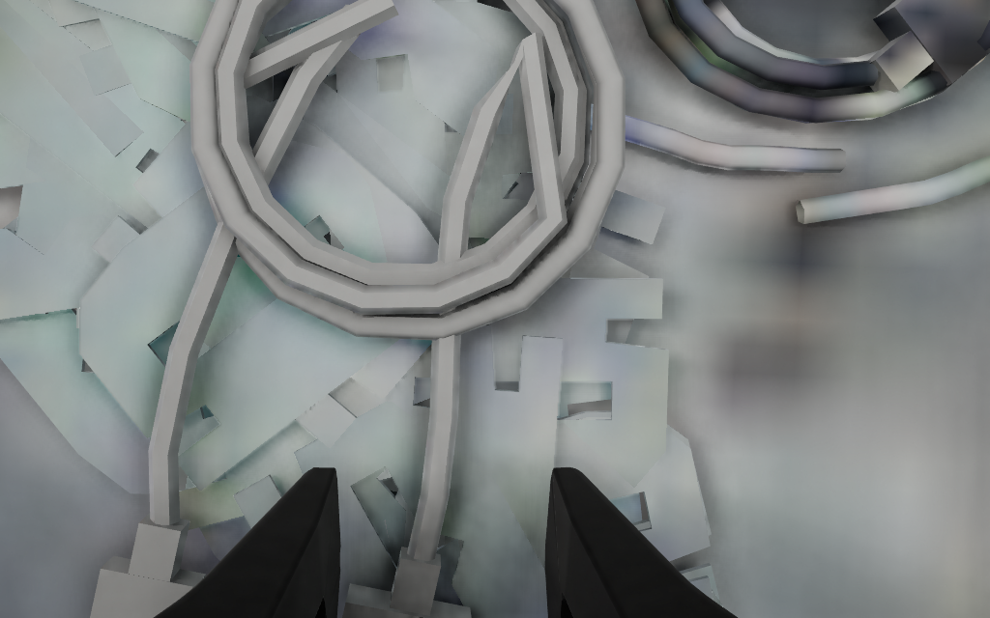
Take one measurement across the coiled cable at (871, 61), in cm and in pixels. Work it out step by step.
Real span ≈ 3.8 cm
Edges: (672, 61), (980, 61)
Apparent span = 980 − 672 = 308 px
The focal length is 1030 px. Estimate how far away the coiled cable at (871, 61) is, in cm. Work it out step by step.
Depth = focal length × real span / apparent span = 1030 × 3.8 / 308 = 12.7 cm
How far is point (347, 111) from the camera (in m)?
0.127
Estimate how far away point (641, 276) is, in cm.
13.3
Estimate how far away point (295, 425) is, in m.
0.128
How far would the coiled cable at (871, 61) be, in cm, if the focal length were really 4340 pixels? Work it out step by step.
Depth = focal length × real span / apparent span = 4340 × 3.8 / 308 = 53.5 cm
